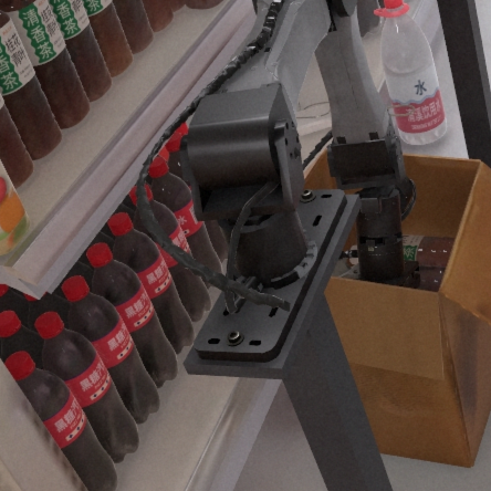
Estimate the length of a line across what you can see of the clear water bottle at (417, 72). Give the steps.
Real size ≈ 9.8 cm
Edges: (386, 79), (435, 69)
Size in the image = √((435 - 386)² + (79 - 69)²) = 50 px
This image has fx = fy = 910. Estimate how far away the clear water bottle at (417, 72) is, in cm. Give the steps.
Distance from the camera = focal length × real size / size in the image = 910 × 9.8 / 50 = 178.4 cm
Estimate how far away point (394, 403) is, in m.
1.158
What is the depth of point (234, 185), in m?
0.703
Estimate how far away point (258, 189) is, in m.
0.714
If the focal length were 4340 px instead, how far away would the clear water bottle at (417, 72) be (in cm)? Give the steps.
Distance from the camera = focal length × real size / size in the image = 4340 × 9.8 / 50 = 850.6 cm
